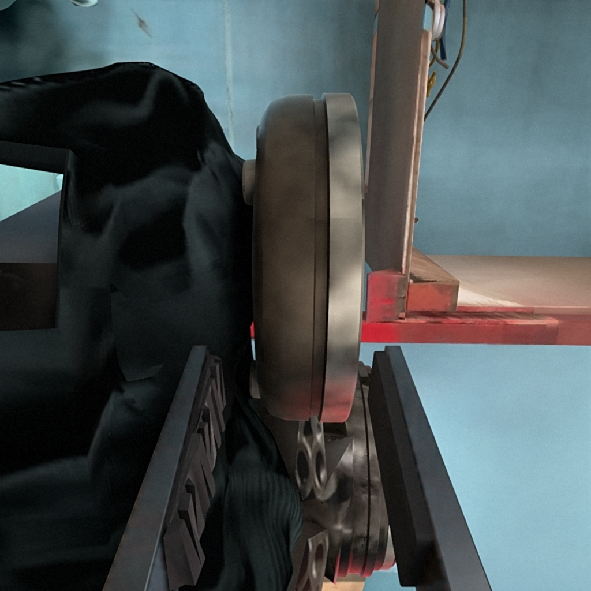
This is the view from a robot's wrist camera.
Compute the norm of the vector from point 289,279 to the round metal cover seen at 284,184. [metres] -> About 0.025 metres apart.
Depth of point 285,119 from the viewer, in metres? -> It's roughly 0.124 metres from the lens.
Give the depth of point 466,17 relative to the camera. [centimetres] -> Estimated at 46.9 centimetres.
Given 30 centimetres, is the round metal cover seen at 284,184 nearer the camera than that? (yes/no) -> Yes.
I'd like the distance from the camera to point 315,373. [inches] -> Somewhere near 4.9 inches.
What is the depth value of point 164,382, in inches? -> I'd say 4.7 inches.
